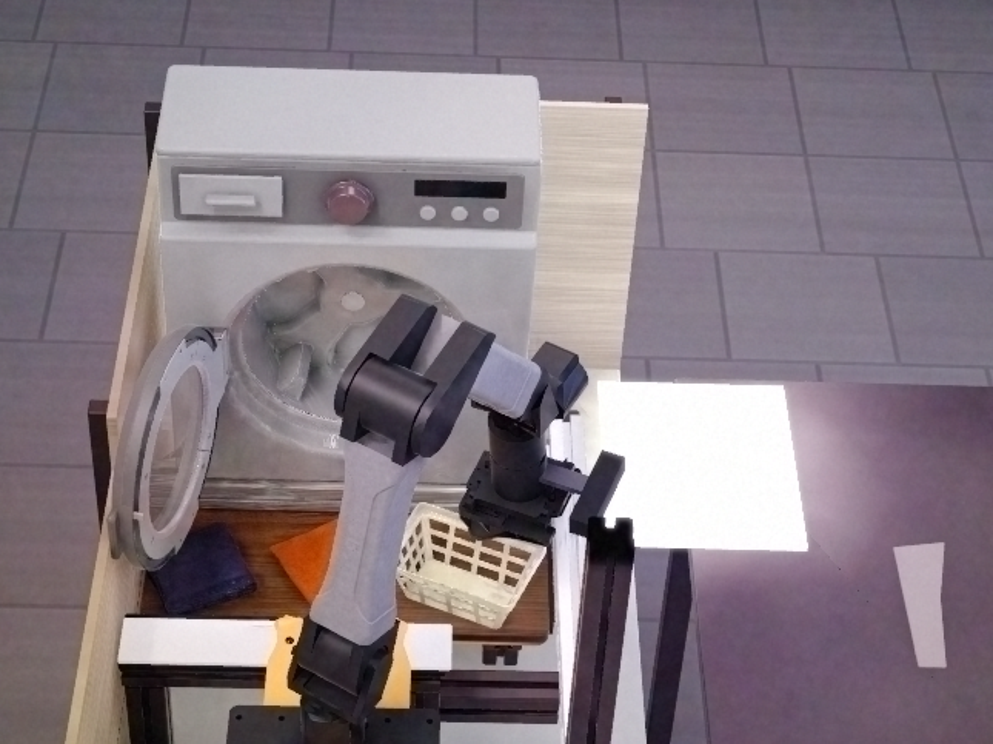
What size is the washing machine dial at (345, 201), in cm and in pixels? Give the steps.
True span ≈ 4.8 cm
Endpoints: (323, 201), (372, 201)
Apparent span = 372 - 323 = 49 px
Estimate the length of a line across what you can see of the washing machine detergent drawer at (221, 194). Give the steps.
True span ≈ 9.9 cm
Endpoints: (180, 194), (281, 196)
Apparent span = √((281 - 180)² + (196 - 194)²) = 101 px
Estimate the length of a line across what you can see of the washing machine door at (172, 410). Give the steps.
True span ≈ 24.6 cm
Endpoints: (141, 569), (190, 323)
Apparent span = √((190 - 141)² + (569 - 323)²) = 251 px
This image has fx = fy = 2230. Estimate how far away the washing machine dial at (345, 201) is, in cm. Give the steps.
Distance = focal length × true span / apparent span = 2230 × 4.8 / 49 = 218.4 cm
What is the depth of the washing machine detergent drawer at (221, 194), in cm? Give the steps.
Distance = focal length × true span / apparent span = 2230 × 9.9 / 101 = 218.6 cm
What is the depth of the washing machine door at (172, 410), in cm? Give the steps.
Distance = focal length × true span / apparent span = 2230 × 24.6 / 251 = 218.6 cm
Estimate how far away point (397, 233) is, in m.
2.236
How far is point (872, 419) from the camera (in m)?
2.811
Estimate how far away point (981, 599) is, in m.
2.592
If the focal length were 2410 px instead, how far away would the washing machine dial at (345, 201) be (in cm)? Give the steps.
Distance = focal length × true span / apparent span = 2410 × 4.8 / 49 = 236.1 cm
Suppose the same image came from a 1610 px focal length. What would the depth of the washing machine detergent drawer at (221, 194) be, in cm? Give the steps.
Distance = focal length × true span / apparent span = 1610 × 9.9 / 101 = 157.8 cm
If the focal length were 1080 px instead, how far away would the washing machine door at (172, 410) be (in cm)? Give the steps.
Distance = focal length × true span / apparent span = 1080 × 24.6 / 251 = 105.8 cm
